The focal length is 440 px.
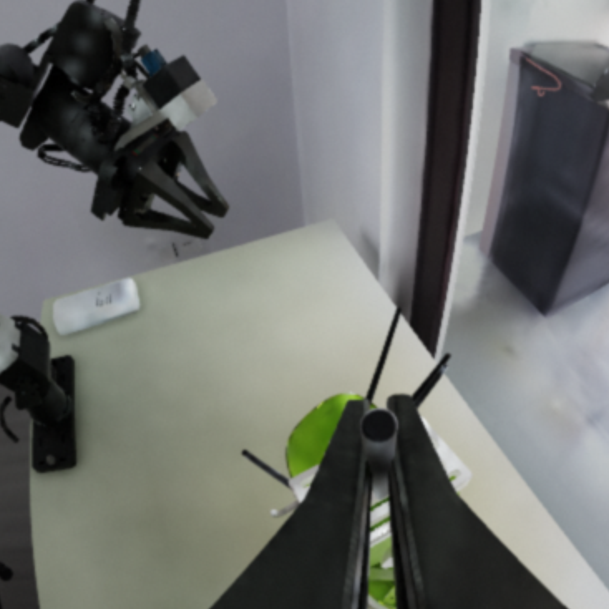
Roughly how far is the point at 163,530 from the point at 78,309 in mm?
402

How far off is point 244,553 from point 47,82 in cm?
52.1

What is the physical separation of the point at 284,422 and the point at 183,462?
144 mm

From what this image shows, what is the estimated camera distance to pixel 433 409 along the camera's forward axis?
57.1cm

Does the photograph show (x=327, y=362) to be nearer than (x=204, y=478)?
No

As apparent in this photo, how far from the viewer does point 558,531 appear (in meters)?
0.42

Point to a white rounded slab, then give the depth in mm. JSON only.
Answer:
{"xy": [103, 309], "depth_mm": 713}

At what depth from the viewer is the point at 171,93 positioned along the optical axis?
28.1 cm

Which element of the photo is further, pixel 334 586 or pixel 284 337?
pixel 284 337

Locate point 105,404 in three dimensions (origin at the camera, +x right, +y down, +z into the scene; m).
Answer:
(-0.293, 0.160, 0.613)

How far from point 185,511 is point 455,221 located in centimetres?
69.7

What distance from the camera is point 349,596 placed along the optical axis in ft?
0.15

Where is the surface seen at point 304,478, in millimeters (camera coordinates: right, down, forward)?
(-2, 139, 336)

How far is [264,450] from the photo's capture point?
0.56m

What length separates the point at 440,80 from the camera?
2.205 feet

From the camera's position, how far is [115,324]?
2.368 feet

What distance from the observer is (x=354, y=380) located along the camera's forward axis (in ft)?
2.03

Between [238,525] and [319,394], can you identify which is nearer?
[238,525]
